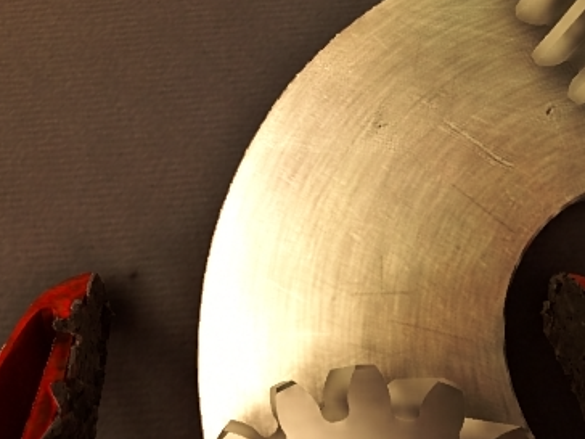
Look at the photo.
i need the depth for point (460, 153)
~4.2 in

i need the depth for point (474, 261)
~4.0 in

i need the depth for point (16, 280)
~4.2 in

i need the depth for point (535, 417)
~4.2 in

i need the depth for point (40, 399)
~2.8 in

